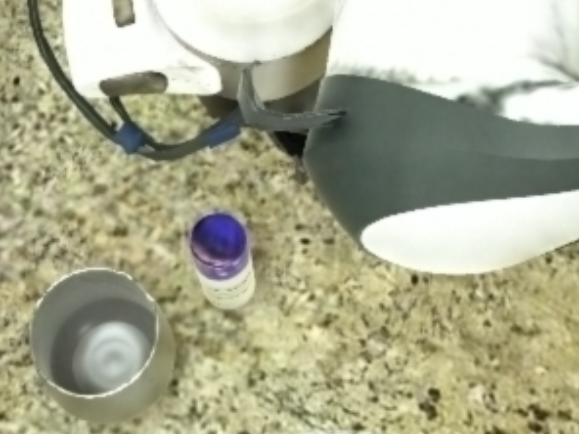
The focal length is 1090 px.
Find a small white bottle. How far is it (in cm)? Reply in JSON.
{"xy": [233, 292], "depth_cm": 72.4}
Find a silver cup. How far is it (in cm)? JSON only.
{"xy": [122, 331], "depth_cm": 75.0}
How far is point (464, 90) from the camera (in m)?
0.343
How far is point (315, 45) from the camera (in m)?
0.465
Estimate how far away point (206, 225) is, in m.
0.675
